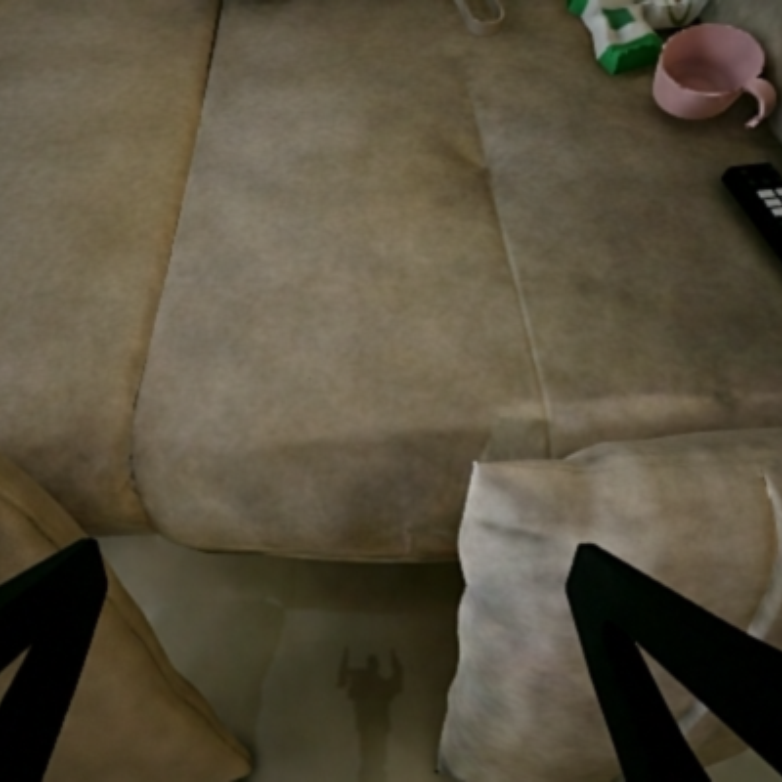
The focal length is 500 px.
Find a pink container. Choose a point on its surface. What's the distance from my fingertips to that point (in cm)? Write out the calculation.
Where the fingertips would meet: pixel (340, 563), depth ≈ 10.6 cm
Pink container: pixel (702, 69), depth ≈ 48.5 cm
Forward = object depth - fingertip depth = 48.5 - 10.6 = 37.9 cm
Right of the fingertips ≈ 34.5 cm
Down from the fingertips ≈ -35.0 cm
Straight-line distance = √(forward² + right² + down²) = √(37.9² + 34.5² + (-35.0)²) = 62.1 cm
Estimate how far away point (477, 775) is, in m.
0.445
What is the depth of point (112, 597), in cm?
33.0
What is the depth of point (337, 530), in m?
0.350
